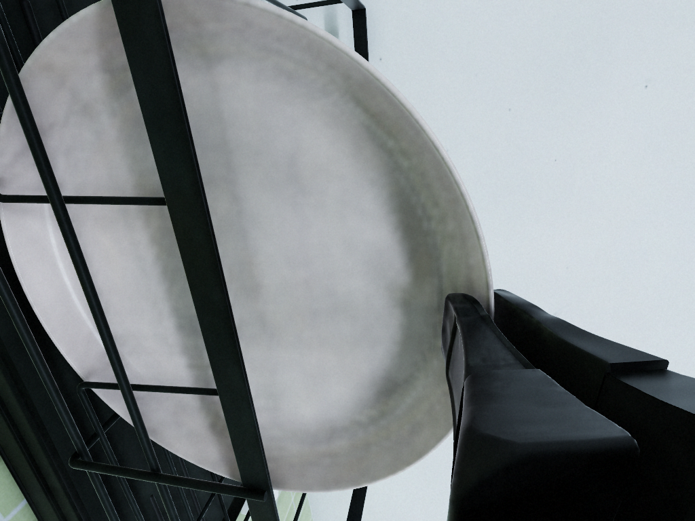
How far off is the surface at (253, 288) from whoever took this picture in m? 0.15 metres.
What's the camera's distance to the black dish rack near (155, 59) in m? 0.09 metres.
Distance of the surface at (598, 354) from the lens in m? 0.07 metres.
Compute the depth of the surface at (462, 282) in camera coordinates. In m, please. 0.12 metres.
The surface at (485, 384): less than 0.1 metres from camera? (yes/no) Yes.
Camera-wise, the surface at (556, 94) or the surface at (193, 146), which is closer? The surface at (193, 146).
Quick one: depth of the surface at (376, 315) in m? 0.14 metres.
